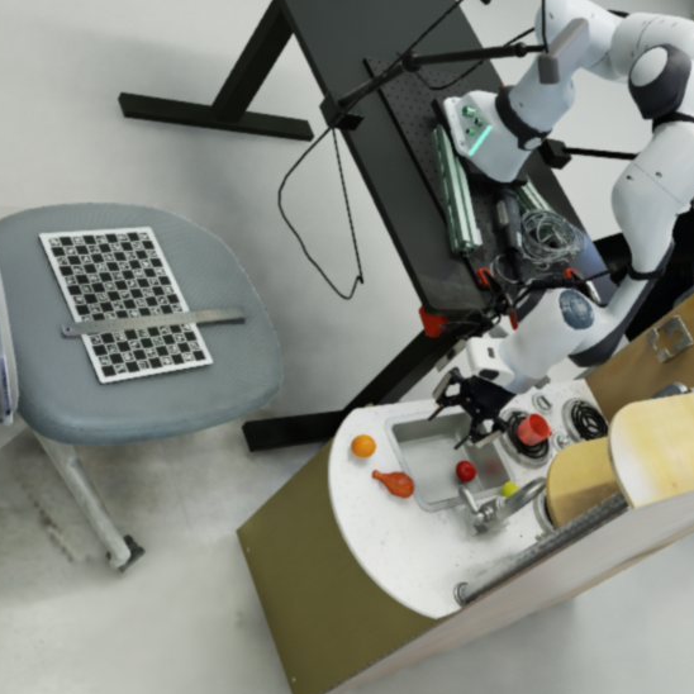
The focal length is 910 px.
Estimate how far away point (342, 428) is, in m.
1.552
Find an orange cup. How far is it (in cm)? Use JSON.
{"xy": [532, 432], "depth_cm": 175.5}
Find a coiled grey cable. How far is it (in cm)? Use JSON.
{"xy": [550, 214], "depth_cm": 192.7}
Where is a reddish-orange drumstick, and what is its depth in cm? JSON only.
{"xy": [398, 484], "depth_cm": 152.5}
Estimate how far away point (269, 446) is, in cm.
210.2
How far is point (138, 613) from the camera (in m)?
1.755
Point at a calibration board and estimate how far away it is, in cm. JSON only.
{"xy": [127, 270], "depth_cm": 159.3}
